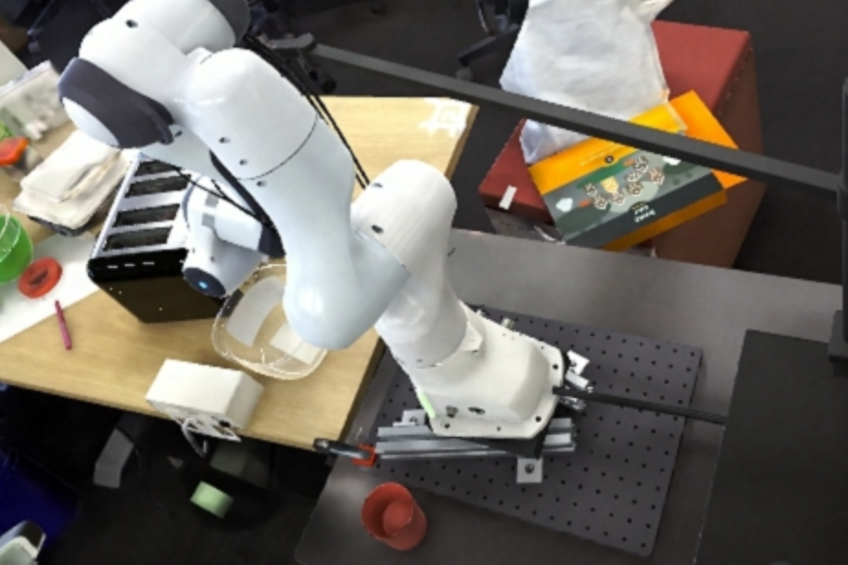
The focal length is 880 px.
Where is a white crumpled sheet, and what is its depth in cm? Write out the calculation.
Location: (593, 33)
Edge pixels: (525, 19), (662, 70)
Size in pixels = sqrt((662 - 525)**2 + (70 - 19)**2) = 146 px
True size ~ 29.2 cm
Depth = focal length * true size / size in pixels = 880 * 29.2 / 146 = 176.0 cm
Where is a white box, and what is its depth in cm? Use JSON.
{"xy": [202, 400], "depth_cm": 141.9}
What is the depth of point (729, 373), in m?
1.25
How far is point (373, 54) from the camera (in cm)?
315.0
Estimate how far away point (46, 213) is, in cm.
179.6
